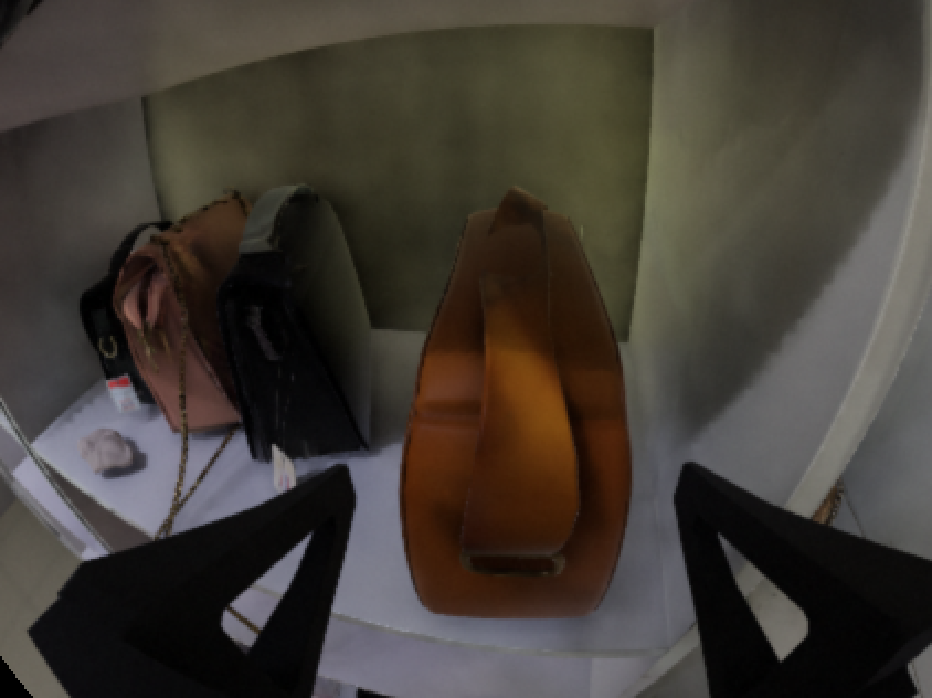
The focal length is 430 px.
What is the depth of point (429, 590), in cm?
15.9
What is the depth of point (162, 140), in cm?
40.7
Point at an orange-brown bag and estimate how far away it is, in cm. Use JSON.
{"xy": [526, 451], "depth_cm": 11.4}
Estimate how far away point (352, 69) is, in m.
0.357
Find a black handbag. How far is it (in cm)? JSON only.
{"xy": [323, 330], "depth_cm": 26.9}
